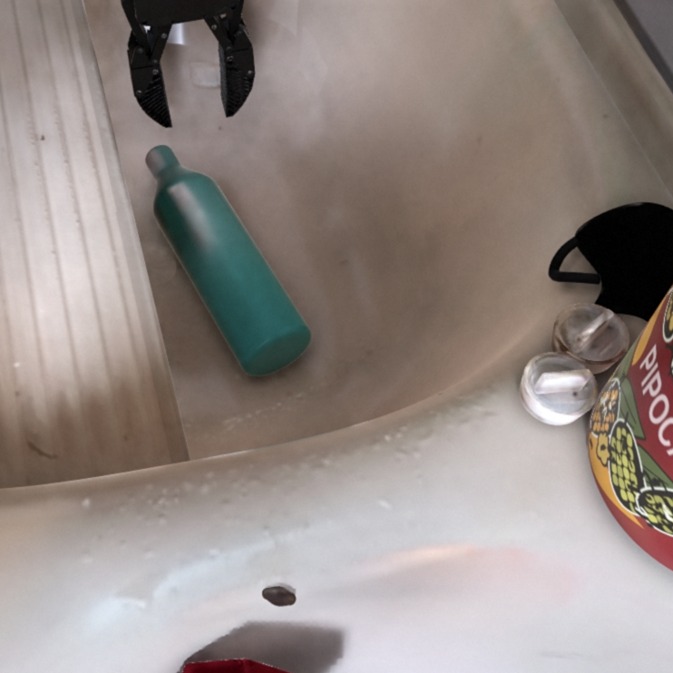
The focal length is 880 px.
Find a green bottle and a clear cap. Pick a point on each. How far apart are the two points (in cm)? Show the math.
Green bottle: pixel (199, 228), depth ≈ 73.6 cm
Clear cap: pixel (543, 392), depth ≈ 44.6 cm
Difference across the image ≈ 22.4 cm
Depth difference = 73.6 − 44.6 = 29.0 cm
Distance = √(difference across the image² + depth difference²) = √(22.4² + 29.0²) = 36.6 cm
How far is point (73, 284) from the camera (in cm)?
55.5
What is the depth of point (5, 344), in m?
0.515
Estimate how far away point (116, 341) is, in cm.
54.4
